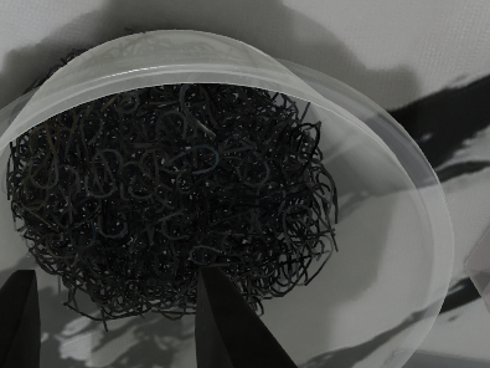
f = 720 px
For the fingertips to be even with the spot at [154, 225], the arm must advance 48 mm.
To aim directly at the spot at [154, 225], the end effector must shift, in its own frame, down.
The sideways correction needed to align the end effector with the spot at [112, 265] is 2 mm to the left.
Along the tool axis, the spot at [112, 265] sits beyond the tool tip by 50 mm.
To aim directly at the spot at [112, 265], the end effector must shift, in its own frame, down.
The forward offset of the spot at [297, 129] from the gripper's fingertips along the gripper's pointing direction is 47 mm.
